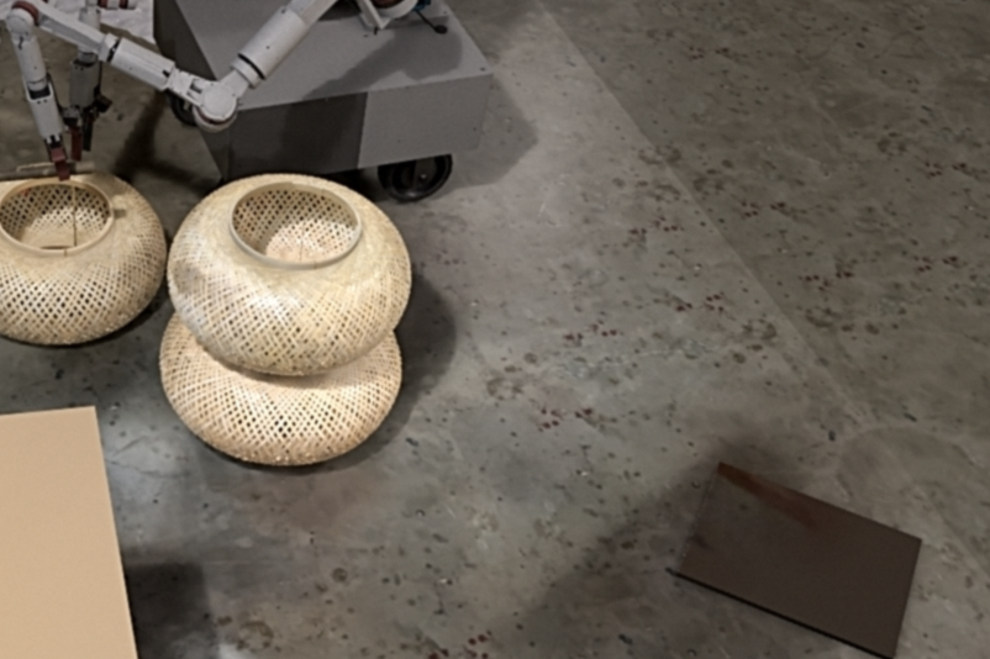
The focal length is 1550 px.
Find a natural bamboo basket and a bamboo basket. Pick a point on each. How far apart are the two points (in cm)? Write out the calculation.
Natural bamboo basket: pixel (236, 269), depth ~ 263.7 cm
Bamboo basket: pixel (216, 373), depth ~ 278.9 cm
Difference across the image ~ 17.7 cm
Depth difference = 278.9 - 263.7 = 15.2 cm
Straight-line distance = sqrt(difference across the image**2 + depth difference**2) = sqrt(17.7**2 + 15.2**2) = 23.3 cm
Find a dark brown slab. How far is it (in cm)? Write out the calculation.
Location: (780, 527)
Edge pixels: (697, 520), (907, 601)
Size in pixels = sqrt((907 - 697)**2 + (601 - 520)**2) = 225 px
True size ~ 39.9 cm
Distance from the camera = focal length * true size / size in pixels = 1550 * 39.9 / 225 = 274.9 cm
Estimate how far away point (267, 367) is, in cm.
276.2
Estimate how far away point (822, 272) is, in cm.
345.0
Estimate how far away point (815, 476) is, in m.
3.03
